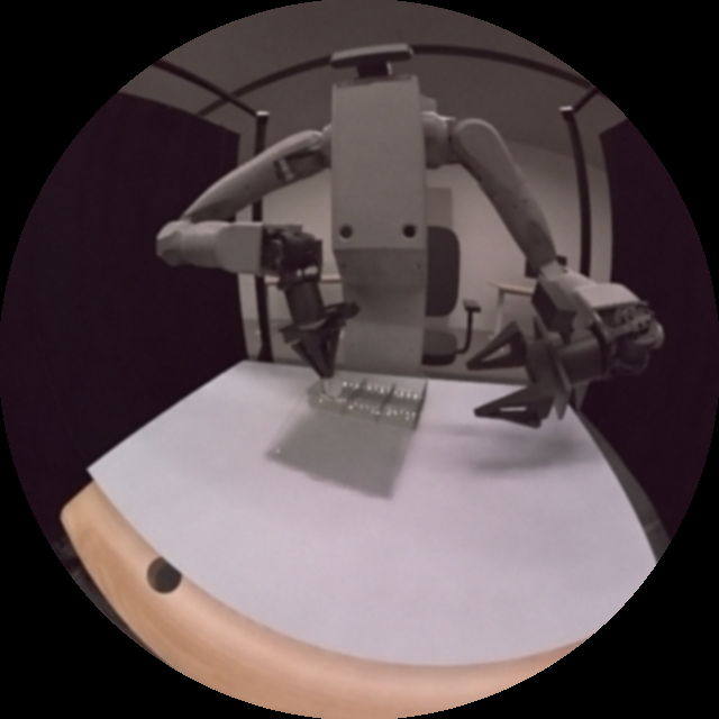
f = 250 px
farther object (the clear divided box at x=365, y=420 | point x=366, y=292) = point x=366, y=292
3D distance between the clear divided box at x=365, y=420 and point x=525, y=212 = 0.571 m
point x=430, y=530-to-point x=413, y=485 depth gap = 0.060 m
